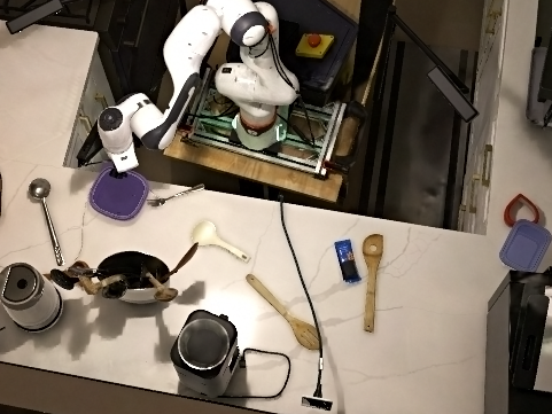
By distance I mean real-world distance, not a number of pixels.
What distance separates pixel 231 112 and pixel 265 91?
41.5 centimetres

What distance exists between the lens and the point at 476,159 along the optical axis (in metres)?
3.51

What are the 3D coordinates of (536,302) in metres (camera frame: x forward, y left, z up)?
(2.440, -0.658, -0.240)

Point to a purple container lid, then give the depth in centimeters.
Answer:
(113, 194), 288.1 centimeters

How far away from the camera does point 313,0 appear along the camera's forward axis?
3185 millimetres

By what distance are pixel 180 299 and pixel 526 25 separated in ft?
4.78

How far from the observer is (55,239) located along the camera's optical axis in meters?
2.87

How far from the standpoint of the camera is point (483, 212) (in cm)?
312.5

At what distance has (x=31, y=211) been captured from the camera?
2.92 m

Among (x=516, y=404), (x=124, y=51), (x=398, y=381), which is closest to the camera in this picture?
(x=516, y=404)

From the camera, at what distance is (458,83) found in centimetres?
259.5

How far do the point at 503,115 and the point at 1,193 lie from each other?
5.266 ft

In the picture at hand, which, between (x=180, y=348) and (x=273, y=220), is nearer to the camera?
(x=180, y=348)

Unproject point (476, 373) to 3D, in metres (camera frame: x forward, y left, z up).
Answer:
(2.723, -0.566, -0.469)

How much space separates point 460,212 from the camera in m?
3.61

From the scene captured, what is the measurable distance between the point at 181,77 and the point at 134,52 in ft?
3.44

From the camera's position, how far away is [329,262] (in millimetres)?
2850

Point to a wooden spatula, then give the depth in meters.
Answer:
(371, 263), 2.842 meters
